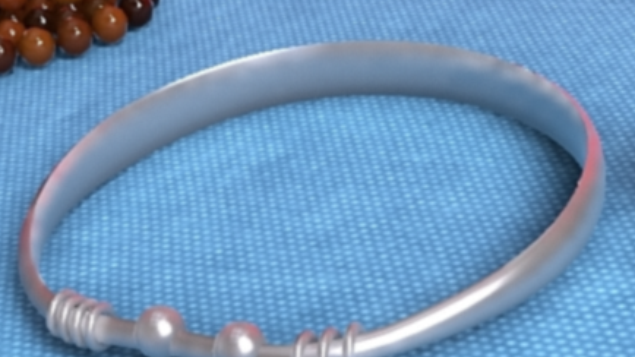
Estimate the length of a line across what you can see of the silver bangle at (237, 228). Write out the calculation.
Physical span ≈ 5.0 cm
Opposite edges: (19, 272), (602, 155)
Apparent span = √((602 − 19)² + (272 − 155)²) = 595 px
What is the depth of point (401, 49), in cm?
16.1
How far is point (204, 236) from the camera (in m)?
0.15
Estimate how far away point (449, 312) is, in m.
0.12
